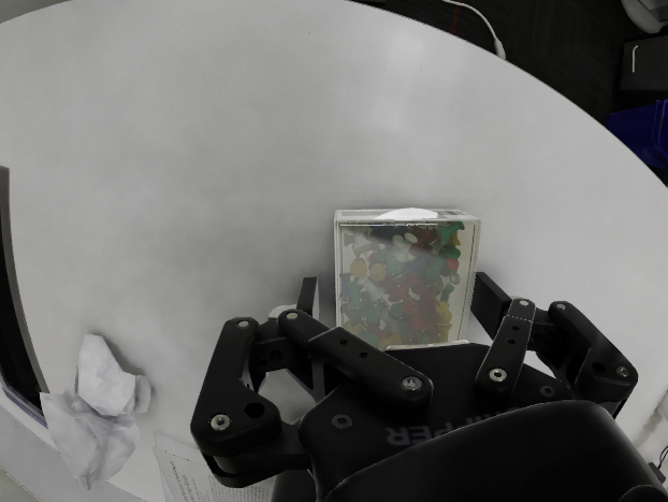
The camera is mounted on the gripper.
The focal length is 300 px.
Between the spot at [168, 495] and the spot at [84, 187], the one more in the foreground is the spot at [84, 187].
The real-world distance between the crumpled white paper @ [97, 409] and the spot at [168, 495] is approximately 252 millimeters.
The crumpled white paper @ [97, 409] sits 143 millimeters from the camera.
Of the spot at [316, 367] and the spot at [357, 411], the more remote from the camera is the spot at [316, 367].
Comparing the spot at [499, 125] and the spot at [592, 474], the more distant object is the spot at [499, 125].
